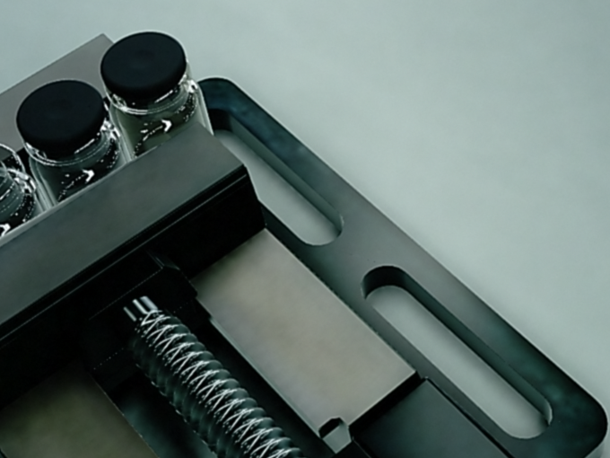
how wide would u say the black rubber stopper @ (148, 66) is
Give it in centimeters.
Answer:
1.9 centimeters
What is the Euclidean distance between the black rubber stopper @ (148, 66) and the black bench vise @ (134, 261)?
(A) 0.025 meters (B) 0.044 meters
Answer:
(B) 0.044 meters
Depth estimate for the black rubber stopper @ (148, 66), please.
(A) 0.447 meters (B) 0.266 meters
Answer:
(B) 0.266 meters
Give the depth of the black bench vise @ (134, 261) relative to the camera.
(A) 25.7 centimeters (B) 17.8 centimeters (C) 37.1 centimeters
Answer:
(A) 25.7 centimeters
